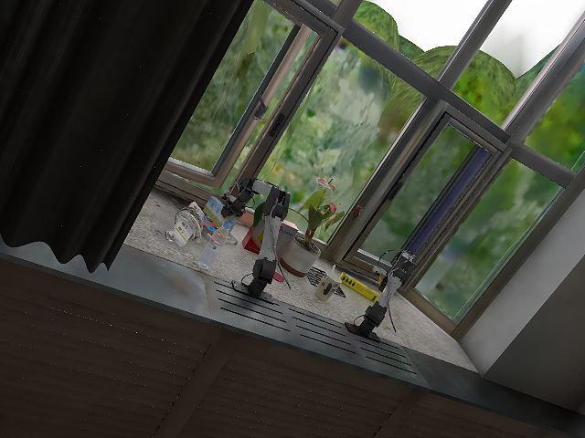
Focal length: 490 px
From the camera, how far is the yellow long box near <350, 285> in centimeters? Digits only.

282

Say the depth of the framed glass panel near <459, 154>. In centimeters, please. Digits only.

286

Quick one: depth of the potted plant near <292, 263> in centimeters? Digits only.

251

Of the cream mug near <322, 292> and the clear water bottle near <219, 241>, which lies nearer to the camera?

clear water bottle

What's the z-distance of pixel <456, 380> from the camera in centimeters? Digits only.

250

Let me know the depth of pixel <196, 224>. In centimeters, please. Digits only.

222

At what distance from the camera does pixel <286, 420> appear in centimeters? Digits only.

210

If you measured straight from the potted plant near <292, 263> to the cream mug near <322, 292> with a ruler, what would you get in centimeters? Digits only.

22

